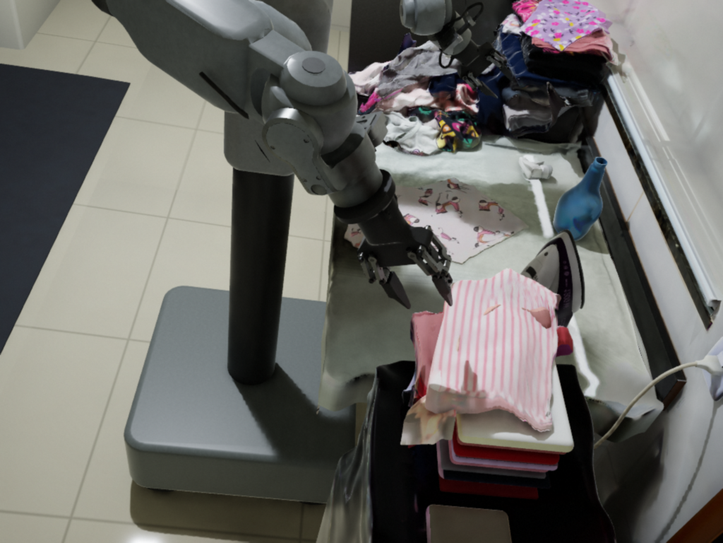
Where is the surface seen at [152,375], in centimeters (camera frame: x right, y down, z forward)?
(-55.8, 27.7, 188.4)

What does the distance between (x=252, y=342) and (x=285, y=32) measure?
94.8cm

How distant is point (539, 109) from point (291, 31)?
926mm

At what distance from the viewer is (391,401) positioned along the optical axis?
1002 mm

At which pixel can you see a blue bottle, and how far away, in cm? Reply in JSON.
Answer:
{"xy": [573, 211], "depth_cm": 152.6}

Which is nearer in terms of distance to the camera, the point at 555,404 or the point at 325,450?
the point at 555,404

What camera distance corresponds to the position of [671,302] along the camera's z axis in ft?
4.322

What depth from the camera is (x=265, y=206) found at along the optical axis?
1.468m

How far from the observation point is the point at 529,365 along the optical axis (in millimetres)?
891

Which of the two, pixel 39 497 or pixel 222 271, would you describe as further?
pixel 222 271

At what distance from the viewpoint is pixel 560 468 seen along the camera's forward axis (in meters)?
0.945

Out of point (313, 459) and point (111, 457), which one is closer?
point (313, 459)

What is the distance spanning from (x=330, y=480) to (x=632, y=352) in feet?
2.791

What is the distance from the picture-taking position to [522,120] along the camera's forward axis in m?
1.748

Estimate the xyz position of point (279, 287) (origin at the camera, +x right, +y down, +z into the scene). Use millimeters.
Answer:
(-197, 38, 1685)

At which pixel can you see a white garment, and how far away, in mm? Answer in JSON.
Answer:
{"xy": [401, 137], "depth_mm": 1706}

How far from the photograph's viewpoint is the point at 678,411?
1.252 m

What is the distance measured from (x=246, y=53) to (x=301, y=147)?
0.108 m

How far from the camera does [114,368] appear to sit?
7.135 ft

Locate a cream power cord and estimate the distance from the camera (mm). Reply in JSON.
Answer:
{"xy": [713, 360], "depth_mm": 1132}
